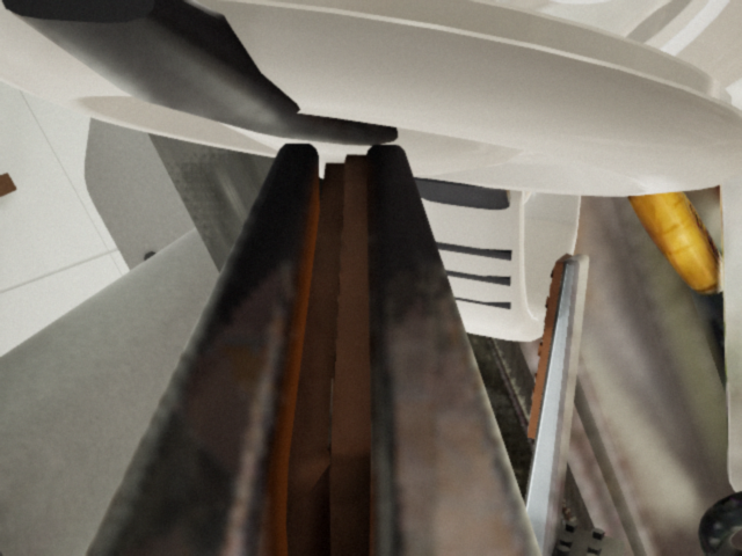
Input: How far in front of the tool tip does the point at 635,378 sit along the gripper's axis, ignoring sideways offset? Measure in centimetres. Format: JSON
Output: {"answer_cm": 27.8}
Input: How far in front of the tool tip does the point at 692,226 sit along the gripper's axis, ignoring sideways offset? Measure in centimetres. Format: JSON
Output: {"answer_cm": 29.4}
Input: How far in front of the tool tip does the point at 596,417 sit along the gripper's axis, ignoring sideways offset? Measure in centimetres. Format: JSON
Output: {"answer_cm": 21.6}
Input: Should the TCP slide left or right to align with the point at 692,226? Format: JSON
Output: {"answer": "right"}
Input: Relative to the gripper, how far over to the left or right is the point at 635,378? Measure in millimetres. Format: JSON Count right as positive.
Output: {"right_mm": 149}
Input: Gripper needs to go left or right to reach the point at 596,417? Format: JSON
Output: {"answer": "right"}
